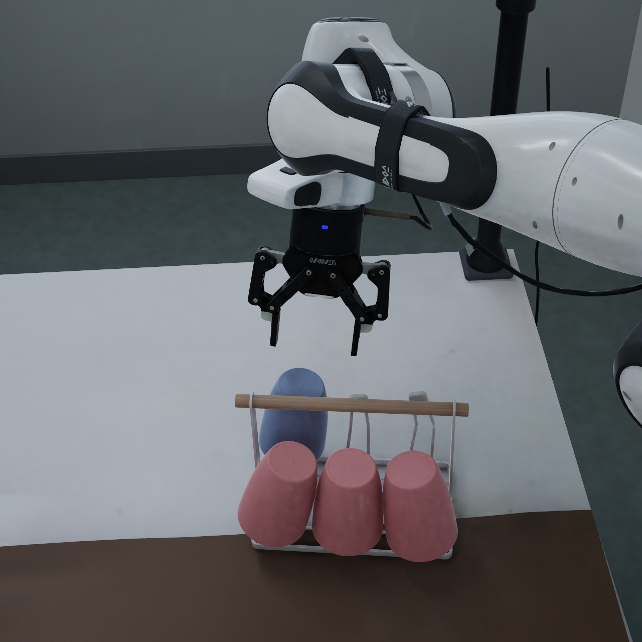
Distance of the pink cup at (x=415, y=536) from camera < 3 m?
yes

I need to know which is nearer the camera, the spot at (x=96, y=135) or the white cup rack at (x=352, y=406).
white cup rack at (x=352, y=406)

Between the spot at (x=340, y=21) and the spot at (x=109, y=9), which is nearer the lens?
spot at (x=340, y=21)

distance from camera to the spot at (x=365, y=623)? Give it in m. A rough figure will do. Just the number.
1.2

If I'm looking through this camera, how far away is the spot at (x=289, y=83)? Give it in m. A rough figure will do. Just the number.
1.0

Estimate the true distance between the pink cup at (x=415, y=536) and the spot at (x=615, y=223). Give it in m. A rough figure will do. Just the number.
0.5

